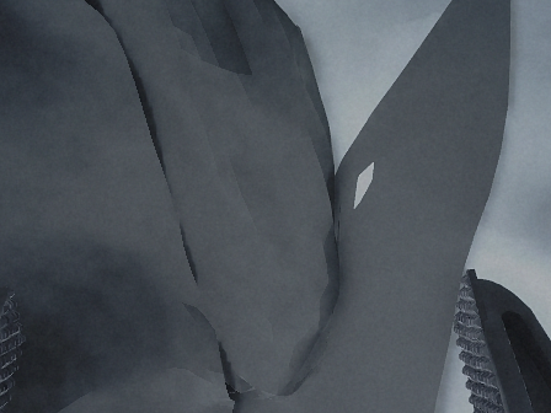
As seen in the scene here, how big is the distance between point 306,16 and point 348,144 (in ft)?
0.070

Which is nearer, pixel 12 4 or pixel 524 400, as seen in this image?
pixel 524 400

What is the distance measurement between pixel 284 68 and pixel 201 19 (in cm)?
1.4

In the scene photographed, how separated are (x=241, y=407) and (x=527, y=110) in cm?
9.8

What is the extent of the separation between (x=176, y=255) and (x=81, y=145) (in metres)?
0.029

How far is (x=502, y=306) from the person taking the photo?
5.12 inches

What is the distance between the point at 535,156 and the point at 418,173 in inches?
0.73

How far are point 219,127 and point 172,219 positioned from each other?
3.0cm

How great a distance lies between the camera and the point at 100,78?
0.522 feet

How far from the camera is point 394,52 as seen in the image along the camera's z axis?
5.33 inches

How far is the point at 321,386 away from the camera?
18.3 cm

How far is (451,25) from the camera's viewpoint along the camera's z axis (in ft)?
0.421

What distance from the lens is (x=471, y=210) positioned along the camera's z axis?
5.66 inches

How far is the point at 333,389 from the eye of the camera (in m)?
0.181

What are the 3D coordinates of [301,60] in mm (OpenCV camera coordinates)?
(4, -21, 141)

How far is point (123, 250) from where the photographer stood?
18.4 cm

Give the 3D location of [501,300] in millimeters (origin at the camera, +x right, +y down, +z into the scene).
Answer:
(31, 13, 131)

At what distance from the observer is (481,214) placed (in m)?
0.143

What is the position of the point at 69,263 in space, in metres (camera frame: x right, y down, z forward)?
(-0.040, 0.011, 0.184)
